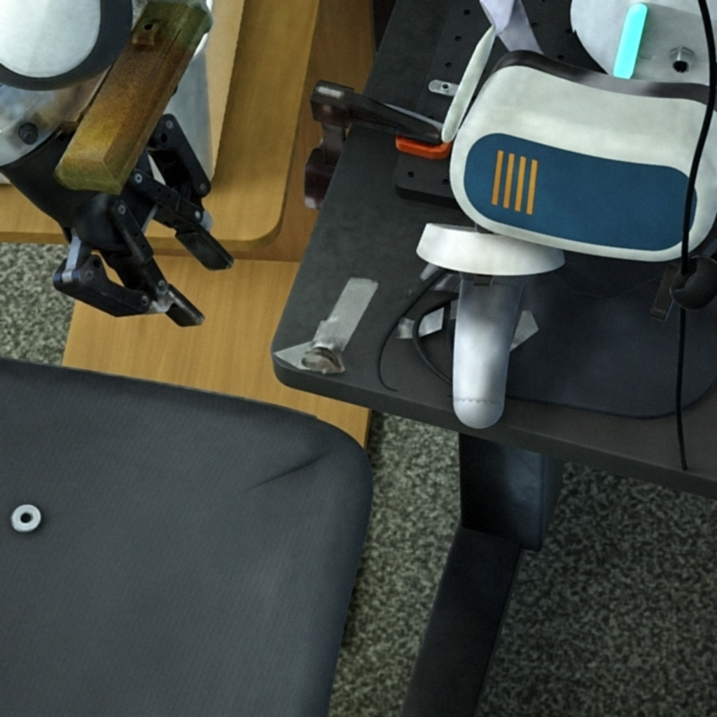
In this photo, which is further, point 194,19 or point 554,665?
point 554,665

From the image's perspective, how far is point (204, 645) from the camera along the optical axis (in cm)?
157.8

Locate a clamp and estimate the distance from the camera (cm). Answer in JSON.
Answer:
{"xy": [363, 110], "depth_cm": 173.6}

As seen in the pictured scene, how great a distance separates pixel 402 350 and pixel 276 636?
0.222 meters

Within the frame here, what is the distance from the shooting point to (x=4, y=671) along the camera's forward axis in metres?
1.570

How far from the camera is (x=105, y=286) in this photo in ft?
4.988

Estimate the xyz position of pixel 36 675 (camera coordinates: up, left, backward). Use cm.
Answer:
(-19.9, 20.3, -156.8)

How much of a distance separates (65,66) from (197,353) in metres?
1.226

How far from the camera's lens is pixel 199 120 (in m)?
1.766

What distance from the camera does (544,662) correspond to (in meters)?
2.366

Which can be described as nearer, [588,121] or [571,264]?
[588,121]

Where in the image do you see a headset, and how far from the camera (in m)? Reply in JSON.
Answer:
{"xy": [601, 143], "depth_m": 1.481}

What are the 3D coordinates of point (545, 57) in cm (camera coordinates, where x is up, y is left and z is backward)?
(18.8, -11.7, -155.8)

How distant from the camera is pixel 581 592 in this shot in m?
2.403

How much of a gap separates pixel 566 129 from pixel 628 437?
243 mm

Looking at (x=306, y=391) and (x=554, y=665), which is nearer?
(x=306, y=391)

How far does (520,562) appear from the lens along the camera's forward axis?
235.4 centimetres

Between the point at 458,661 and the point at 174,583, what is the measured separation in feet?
2.371

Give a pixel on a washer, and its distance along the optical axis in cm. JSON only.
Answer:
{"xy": [36, 518], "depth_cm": 161.5}

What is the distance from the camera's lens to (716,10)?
165.7cm
